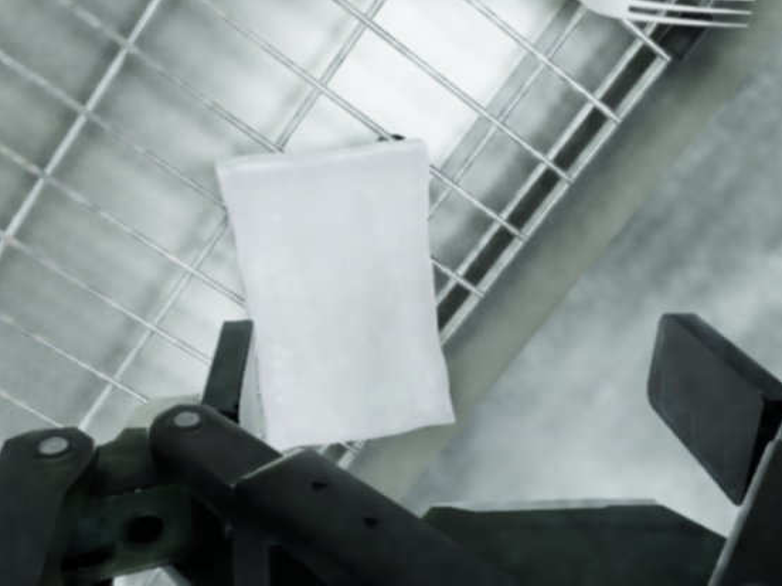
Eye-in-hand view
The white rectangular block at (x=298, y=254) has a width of 6.6 centimetres.
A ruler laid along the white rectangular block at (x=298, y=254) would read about 10.6 centimetres.
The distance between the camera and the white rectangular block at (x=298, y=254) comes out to 25.7 centimetres.
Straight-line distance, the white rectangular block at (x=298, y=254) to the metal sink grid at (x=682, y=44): 15.5 centimetres.
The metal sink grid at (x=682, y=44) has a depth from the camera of 26.6 centimetres.
